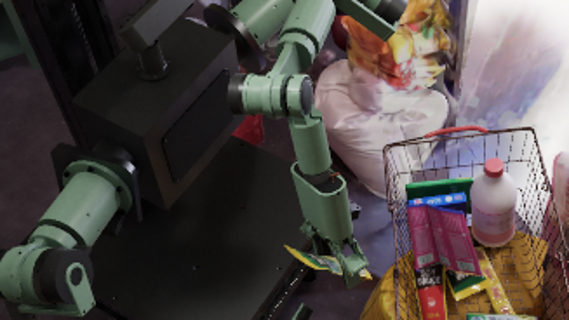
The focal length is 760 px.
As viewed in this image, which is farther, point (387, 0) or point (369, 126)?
point (369, 126)

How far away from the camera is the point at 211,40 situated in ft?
4.57

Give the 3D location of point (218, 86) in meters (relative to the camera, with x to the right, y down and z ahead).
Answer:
(-0.123, -0.137, 1.407)

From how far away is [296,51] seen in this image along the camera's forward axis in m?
1.05

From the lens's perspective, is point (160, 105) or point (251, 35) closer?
point (160, 105)

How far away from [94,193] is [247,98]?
39.5 centimetres

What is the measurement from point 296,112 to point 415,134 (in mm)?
1206

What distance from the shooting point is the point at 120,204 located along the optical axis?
4.297 ft

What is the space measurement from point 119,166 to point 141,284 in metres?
0.50

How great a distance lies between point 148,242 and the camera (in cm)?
174.4

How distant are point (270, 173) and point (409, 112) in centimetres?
48.4

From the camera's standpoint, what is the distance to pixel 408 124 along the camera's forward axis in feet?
6.92

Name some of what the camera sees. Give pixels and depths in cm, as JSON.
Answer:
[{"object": "pink sachet strip", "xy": [434, 239], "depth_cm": 152.3}, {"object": "bottle", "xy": [498, 223], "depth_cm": 152.1}, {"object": "wire basket", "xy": [395, 275], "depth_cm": 138.5}]

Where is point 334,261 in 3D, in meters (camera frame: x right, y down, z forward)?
(0.078, 0.158, 1.166)

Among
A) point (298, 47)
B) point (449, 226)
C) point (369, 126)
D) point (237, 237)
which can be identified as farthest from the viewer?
point (369, 126)

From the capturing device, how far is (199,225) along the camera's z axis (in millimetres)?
1765

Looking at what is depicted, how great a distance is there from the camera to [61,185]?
1344mm

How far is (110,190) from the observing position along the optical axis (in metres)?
1.28
